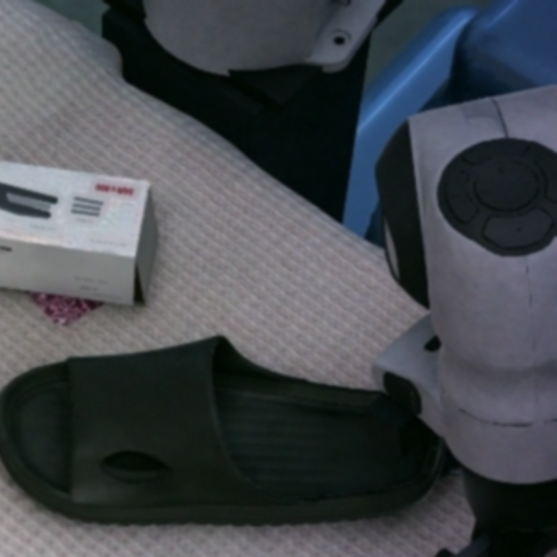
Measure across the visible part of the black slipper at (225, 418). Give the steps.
True size ~ 11.8 cm
Endpoints: (225, 336), (225, 526)
Size in the image = 526 - 336 = 190 px
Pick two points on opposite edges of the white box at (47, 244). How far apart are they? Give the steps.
True size ~ 8.1 cm
Endpoints: (41, 291), (59, 169)
Size in the image = sqrt((59 - 41)**2 + (291 - 169)**2) = 123 px
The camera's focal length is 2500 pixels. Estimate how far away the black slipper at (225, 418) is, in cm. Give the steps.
Depth = focal length * true size / size in the image = 2500 * 11.8 / 190 = 155.3 cm
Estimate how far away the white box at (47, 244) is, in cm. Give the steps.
Depth = focal length * true size / size in the image = 2500 * 8.1 / 123 = 164.6 cm
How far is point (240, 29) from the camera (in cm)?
172.0
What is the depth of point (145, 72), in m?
1.802
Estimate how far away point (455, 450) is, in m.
1.354
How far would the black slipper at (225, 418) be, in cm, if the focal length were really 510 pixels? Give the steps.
Depth = focal length * true size / size in the image = 510 * 11.8 / 190 = 31.7 cm
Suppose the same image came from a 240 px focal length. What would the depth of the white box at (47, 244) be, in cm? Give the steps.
Depth = focal length * true size / size in the image = 240 * 8.1 / 123 = 15.8 cm
